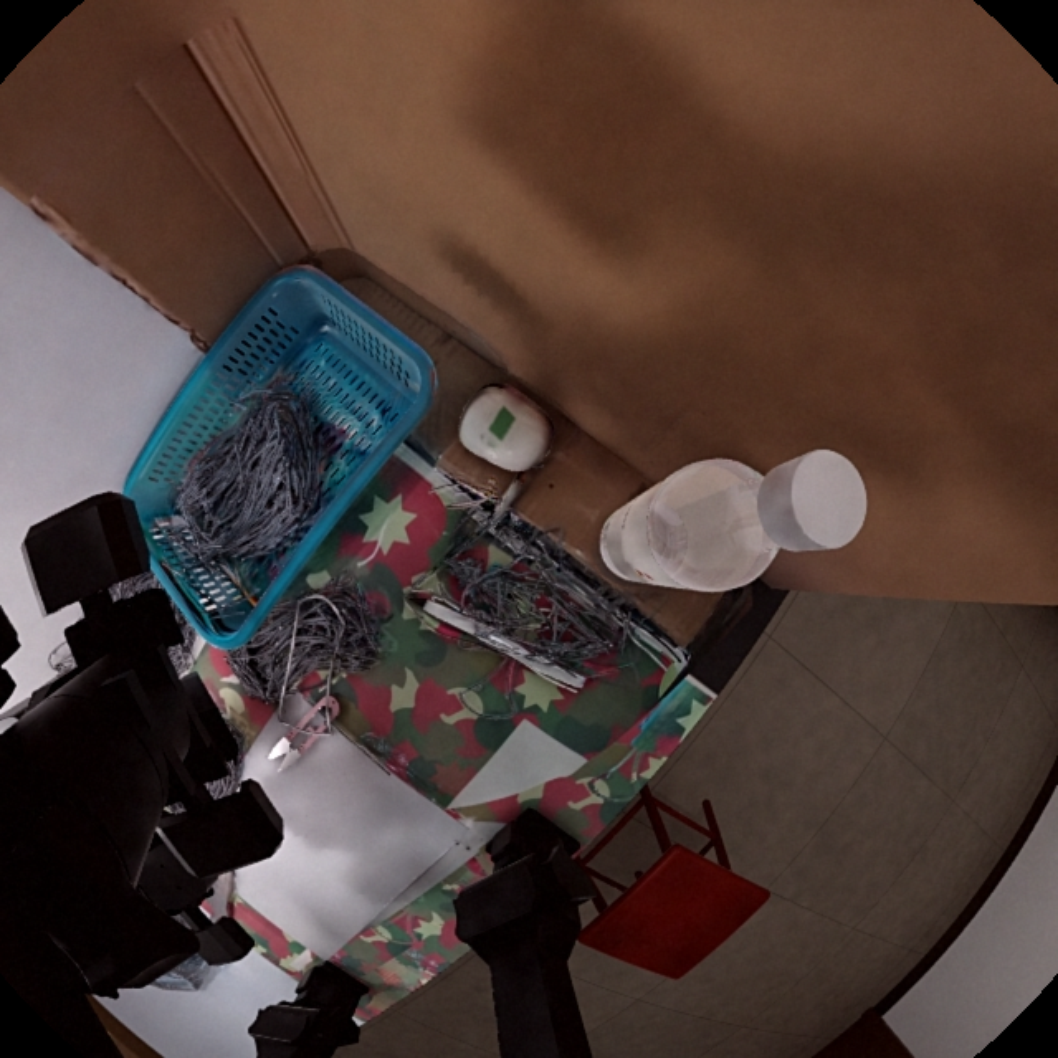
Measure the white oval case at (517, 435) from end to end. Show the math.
Real size ~ 7.6 cm
Edge pixels: (468, 403), (547, 455)
Size in the image = sqrt((547 - 468)**2 + (455 - 403)**2) = 95 px
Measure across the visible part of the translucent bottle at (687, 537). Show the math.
Real size ~ 5.3 cm
Edge pixels: (674, 473), (698, 589)
Size in the image = sqrt((698 - 674)**2 + (589 - 473)**2) = 118 px
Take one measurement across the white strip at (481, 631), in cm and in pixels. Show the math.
Real size ~ 10.8 cm
Edge pixels: (411, 596), (526, 654)
Size in the image = sqrt((526 - 411)**2 + (654 - 596)**2) = 129 px
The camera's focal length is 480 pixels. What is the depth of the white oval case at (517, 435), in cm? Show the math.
Distance from the camera = focal length * real size / size in the image = 480 * 7.6 / 95 = 38.4 cm
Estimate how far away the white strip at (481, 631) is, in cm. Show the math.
Distance from the camera = focal length * real size / size in the image = 480 * 10.8 / 129 = 40.2 cm
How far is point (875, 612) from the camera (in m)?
1.119
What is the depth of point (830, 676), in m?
1.106
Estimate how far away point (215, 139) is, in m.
0.190
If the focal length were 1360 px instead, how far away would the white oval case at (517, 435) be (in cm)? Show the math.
Distance from the camera = focal length * real size / size in the image = 1360 * 7.6 / 95 = 108.8 cm
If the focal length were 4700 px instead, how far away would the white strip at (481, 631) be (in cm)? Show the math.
Distance from the camera = focal length * real size / size in the image = 4700 * 10.8 / 129 = 393.5 cm
